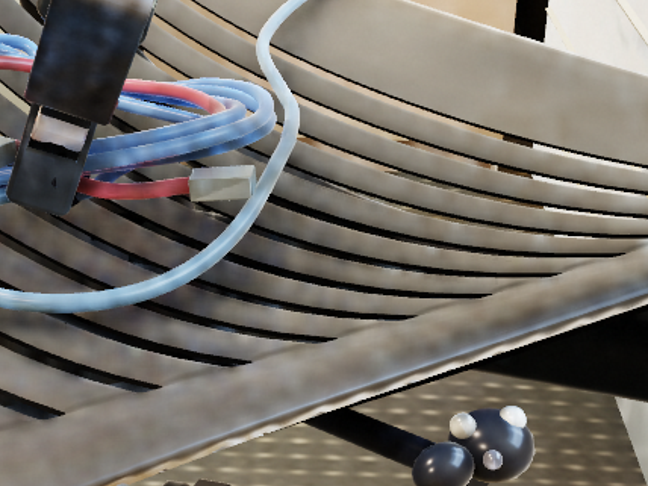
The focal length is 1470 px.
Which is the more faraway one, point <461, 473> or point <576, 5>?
point <576, 5>
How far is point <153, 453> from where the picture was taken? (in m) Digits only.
0.309
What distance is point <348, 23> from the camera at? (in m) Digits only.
0.705
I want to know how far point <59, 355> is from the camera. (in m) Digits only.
0.386
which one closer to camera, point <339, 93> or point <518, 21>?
point <339, 93>
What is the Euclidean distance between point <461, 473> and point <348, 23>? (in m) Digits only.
0.403
